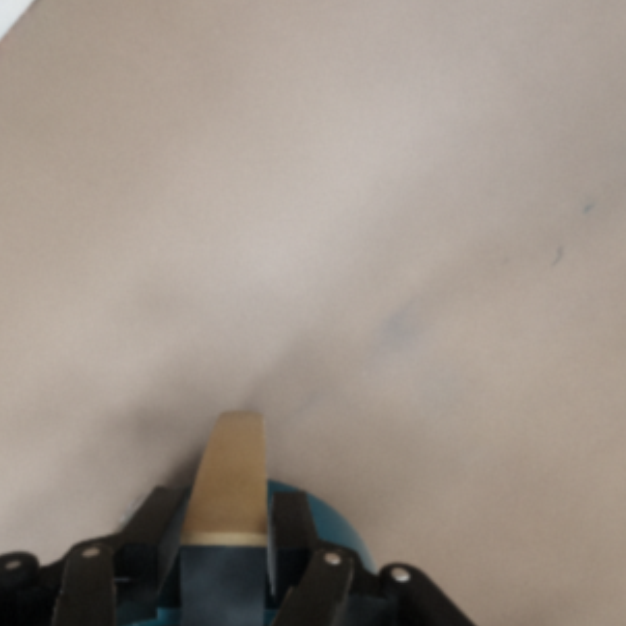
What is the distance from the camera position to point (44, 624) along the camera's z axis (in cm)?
7.1

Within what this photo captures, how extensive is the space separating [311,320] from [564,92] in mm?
214

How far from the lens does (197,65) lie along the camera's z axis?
0.243m

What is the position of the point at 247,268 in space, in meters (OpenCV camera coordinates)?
(-0.049, -0.026, 0.251)

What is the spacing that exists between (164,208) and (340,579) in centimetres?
23.6

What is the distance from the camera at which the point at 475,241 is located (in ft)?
0.899

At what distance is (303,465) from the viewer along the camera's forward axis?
26.2 cm

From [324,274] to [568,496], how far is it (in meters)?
0.272

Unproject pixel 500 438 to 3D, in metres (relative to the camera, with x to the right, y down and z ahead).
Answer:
(0.144, 0.104, 0.284)

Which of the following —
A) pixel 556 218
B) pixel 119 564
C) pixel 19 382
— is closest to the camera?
pixel 119 564

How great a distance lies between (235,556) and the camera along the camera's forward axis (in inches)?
4.78

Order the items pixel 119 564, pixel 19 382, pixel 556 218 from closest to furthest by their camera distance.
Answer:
pixel 119 564, pixel 19 382, pixel 556 218

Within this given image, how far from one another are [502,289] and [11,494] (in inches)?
15.92

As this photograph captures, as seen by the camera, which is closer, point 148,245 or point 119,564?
point 119,564

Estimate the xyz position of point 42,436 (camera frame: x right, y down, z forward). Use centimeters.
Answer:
(-20.8, 9.6, 23.2)

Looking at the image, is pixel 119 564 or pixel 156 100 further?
pixel 156 100

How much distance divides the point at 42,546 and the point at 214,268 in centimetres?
26.6

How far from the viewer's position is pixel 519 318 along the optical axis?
11.08 inches

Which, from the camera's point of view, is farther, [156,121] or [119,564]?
[156,121]

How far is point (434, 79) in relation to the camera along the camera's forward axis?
0.870ft

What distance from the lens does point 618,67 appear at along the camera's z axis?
282 millimetres

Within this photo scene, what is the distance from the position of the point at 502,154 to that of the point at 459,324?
113mm

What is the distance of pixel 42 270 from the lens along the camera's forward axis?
231 mm
